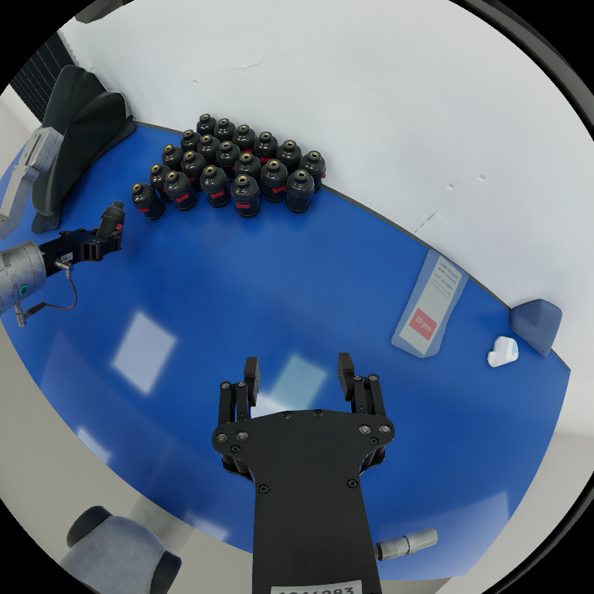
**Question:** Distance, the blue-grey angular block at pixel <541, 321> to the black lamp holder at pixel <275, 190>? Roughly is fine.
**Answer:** Roughly 50 cm.

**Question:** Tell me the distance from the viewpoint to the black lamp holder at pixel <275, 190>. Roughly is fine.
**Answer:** Approximately 33 cm.

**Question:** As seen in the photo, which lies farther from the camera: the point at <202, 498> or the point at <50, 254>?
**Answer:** The point at <202, 498> is further away.

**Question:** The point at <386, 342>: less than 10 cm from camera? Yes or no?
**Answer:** no

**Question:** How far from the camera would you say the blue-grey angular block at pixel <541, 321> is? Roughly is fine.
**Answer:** It's about 28 cm away.

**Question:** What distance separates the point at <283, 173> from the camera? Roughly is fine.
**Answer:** Its depth is about 31 cm.

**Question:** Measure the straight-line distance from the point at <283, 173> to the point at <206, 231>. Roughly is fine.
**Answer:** Estimated: 15 cm.

